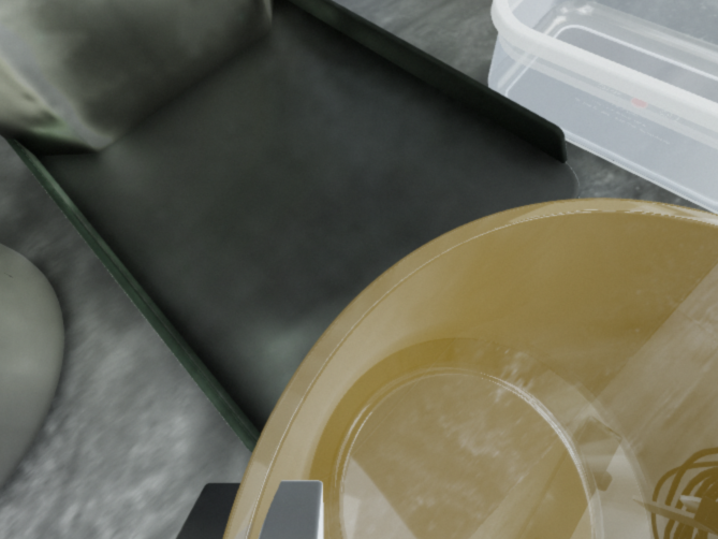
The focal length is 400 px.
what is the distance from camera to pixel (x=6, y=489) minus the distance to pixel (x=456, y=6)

-10.9 centimetres.

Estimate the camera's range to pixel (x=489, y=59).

27.0 centimetres.

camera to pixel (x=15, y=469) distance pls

18.4 centimetres.

